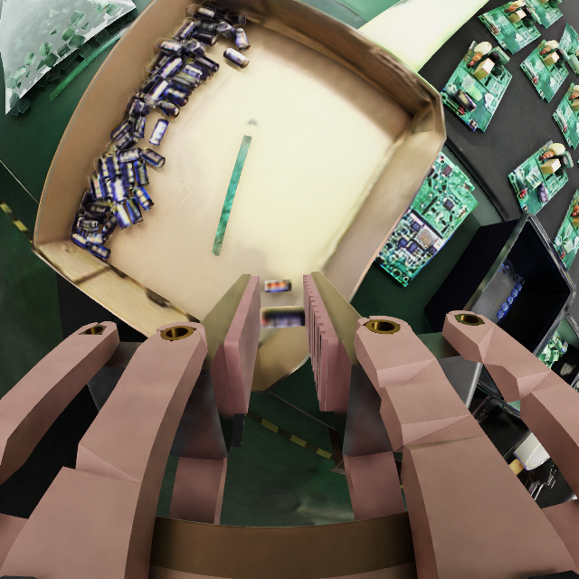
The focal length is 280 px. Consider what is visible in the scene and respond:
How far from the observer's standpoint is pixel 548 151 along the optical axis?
0.16 metres

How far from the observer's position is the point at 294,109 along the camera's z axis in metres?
0.16

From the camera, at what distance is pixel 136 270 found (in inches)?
7.42

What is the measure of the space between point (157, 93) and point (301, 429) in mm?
1227

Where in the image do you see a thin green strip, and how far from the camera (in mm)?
(232, 194), 173 mm

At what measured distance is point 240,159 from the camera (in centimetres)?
16.7

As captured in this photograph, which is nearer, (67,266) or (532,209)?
(67,266)

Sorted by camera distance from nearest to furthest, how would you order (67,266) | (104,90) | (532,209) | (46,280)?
(104,90) → (67,266) → (532,209) → (46,280)

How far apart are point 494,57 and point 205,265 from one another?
277mm

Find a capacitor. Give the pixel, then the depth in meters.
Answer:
(272, 317), 0.106 meters

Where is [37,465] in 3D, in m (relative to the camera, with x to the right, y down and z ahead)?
(-0.324, 0.226, 0.208)

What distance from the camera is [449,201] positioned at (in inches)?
6.40

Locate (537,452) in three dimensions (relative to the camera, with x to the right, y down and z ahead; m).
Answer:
(0.337, 0.221, 0.231)

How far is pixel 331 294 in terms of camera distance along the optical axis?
80 millimetres

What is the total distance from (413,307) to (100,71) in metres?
0.27

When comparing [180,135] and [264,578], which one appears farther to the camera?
[180,135]

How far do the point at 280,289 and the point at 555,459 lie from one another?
0.17m

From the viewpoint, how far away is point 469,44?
13.6 centimetres

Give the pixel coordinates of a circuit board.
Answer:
(535, 82)

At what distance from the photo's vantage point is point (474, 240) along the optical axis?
0.18 m
